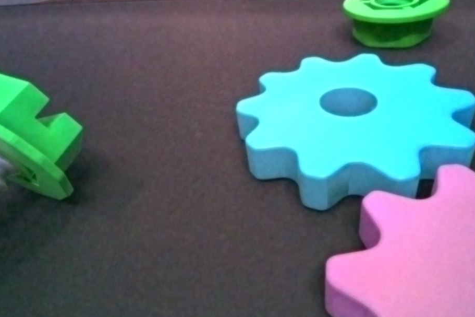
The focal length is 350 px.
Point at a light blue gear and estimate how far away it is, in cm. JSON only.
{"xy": [332, 154], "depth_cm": 6.9}
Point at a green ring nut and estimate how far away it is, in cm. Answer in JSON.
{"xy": [392, 16], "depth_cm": 11.3}
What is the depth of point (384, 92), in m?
0.084
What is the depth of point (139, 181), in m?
0.086
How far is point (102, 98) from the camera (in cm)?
12.6
